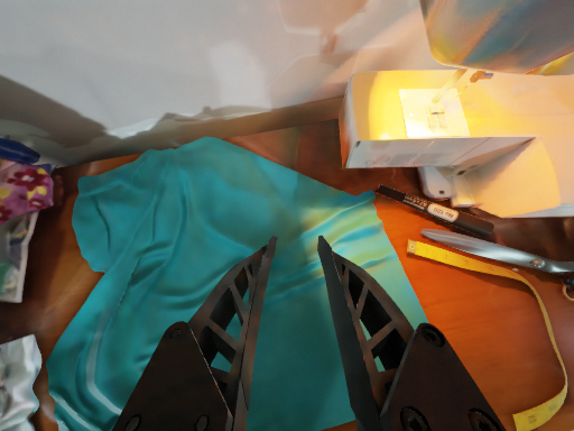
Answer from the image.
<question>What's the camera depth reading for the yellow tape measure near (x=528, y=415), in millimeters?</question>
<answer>That's 192 mm.</answer>
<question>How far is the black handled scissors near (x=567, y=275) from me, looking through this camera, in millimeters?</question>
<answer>I'd say 214 mm.</answer>
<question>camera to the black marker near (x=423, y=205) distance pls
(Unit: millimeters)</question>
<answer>The camera is 238 mm from the black marker near (x=423, y=205).</answer>
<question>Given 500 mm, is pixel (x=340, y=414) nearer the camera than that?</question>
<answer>Yes.</answer>
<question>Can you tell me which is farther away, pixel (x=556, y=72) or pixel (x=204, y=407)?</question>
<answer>Pixel (x=556, y=72) is further away.</answer>
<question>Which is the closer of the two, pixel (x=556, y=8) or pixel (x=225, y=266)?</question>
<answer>It looks like pixel (x=556, y=8) is nearer.</answer>
